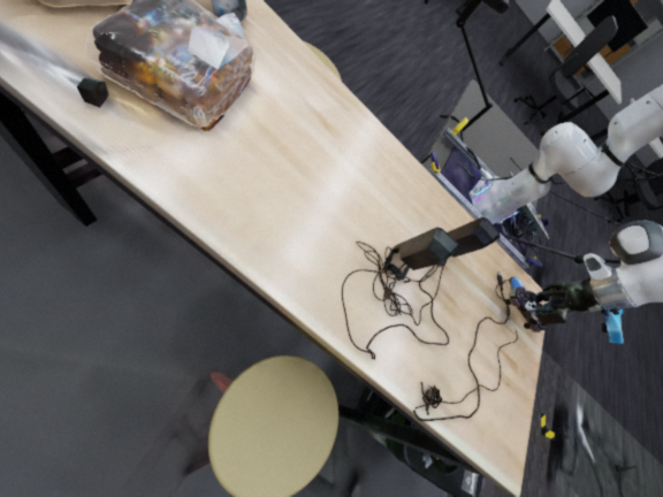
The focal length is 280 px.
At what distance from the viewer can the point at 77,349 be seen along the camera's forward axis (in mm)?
1186

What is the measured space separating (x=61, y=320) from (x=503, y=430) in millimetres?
1542

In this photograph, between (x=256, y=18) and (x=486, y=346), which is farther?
(x=256, y=18)

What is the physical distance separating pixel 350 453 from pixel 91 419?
1.084 metres

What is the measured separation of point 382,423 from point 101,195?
5.075ft

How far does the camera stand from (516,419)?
664 millimetres

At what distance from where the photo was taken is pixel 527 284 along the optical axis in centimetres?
86.0

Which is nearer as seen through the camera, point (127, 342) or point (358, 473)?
point (127, 342)

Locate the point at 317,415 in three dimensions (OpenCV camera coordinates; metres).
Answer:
(-0.029, 0.464, 0.795)

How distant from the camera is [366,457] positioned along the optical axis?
4.694 ft

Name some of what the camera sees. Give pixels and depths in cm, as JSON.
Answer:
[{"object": "stool", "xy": [266, 404], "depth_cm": 76.0}, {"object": "small black block", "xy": [88, 88], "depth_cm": 49.6}, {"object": "packaged baked goods", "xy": [180, 81], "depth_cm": 50.3}]

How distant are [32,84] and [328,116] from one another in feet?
1.735

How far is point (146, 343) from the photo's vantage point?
4.153ft

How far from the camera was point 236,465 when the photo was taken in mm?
698

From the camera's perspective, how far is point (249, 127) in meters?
0.634

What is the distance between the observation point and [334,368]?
1.513 m

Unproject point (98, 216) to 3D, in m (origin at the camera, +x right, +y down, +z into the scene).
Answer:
(-0.990, -0.141, 1.350)

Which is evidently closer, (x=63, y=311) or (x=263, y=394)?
(x=263, y=394)
